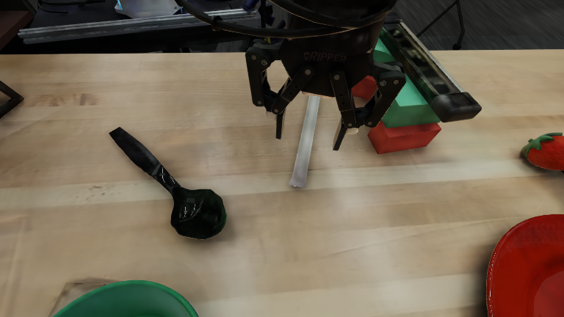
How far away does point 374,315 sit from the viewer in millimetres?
217

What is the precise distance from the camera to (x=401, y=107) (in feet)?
0.889

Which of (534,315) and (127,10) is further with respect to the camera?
(127,10)

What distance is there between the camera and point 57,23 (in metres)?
0.631

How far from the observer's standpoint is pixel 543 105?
0.393 m

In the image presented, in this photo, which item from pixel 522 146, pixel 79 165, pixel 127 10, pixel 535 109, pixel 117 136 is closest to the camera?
pixel 79 165

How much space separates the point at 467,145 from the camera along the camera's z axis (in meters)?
0.337

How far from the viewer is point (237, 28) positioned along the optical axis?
0.136 m

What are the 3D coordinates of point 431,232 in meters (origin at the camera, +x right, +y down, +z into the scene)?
(0.165, 0.082, 0.263)

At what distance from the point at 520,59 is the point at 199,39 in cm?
77.3

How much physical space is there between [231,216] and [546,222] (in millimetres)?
333

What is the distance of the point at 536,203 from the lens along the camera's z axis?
290 mm

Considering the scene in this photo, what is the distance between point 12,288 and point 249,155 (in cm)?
25.3

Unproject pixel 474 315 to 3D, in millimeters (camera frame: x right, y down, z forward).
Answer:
(179, 146, 221)

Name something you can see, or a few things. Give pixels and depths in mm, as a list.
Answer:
- red block [422,133]: 299 mm
- black spoon [205,219]: 249 mm
- spirit level [449,99]: 254 mm
- wrapped straw [311,124]: 330 mm

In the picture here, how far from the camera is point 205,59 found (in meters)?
0.420

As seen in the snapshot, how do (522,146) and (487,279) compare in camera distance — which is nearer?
(487,279)

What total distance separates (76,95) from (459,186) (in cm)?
54.9
